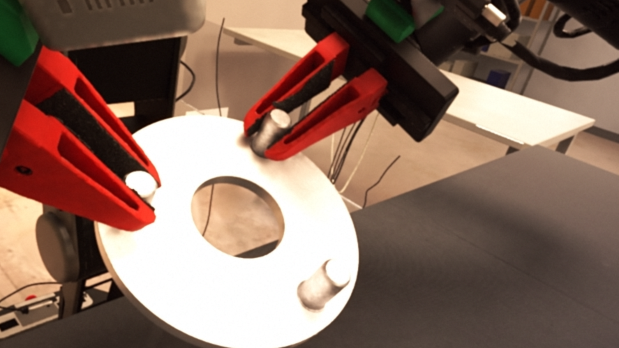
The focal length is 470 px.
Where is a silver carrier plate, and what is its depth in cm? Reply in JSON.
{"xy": [164, 255], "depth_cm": 20.9}
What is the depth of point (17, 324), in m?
1.061
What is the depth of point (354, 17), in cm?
25.9
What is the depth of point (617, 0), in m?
0.318
